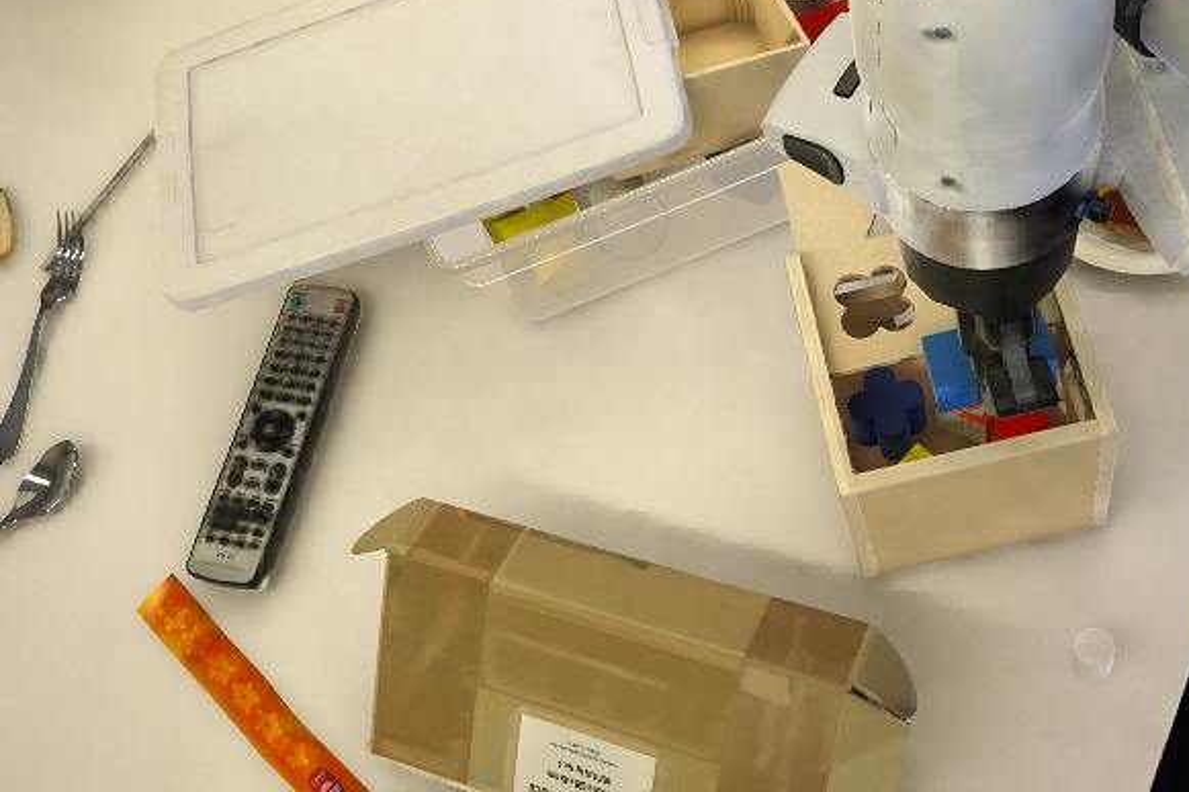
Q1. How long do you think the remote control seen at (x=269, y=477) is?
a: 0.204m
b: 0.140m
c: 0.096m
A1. a

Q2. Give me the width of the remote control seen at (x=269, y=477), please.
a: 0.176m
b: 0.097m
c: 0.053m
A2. c

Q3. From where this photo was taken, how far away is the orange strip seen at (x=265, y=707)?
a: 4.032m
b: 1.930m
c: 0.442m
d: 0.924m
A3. d

